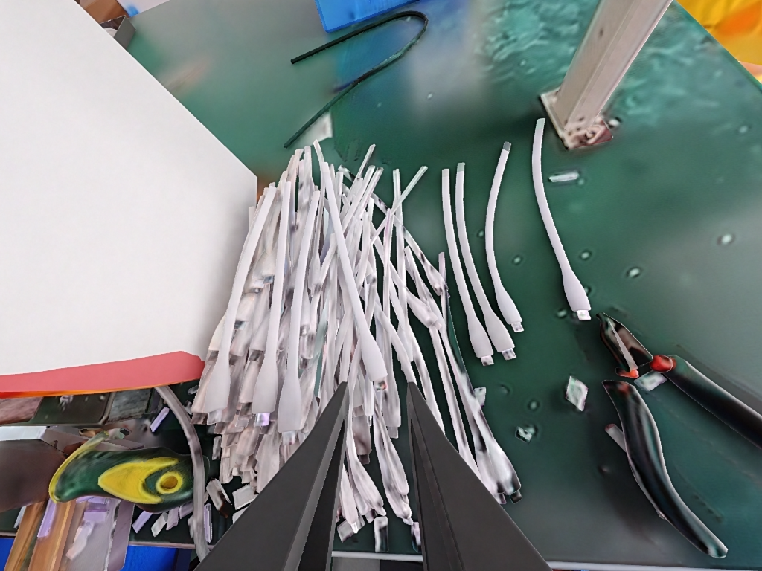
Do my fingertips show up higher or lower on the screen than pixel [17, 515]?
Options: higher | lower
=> higher
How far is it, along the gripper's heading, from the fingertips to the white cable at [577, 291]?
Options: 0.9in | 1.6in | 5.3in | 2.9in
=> 2.9in
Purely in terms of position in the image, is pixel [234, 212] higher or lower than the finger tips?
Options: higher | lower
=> higher
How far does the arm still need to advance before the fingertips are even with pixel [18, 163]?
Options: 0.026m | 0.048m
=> 0.048m
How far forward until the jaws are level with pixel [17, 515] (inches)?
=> 0.3in
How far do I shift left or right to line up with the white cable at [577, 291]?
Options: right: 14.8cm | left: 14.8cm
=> right: 14.8cm
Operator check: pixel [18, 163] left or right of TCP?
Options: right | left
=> left
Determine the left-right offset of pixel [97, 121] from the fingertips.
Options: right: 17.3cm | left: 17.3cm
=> left: 17.3cm
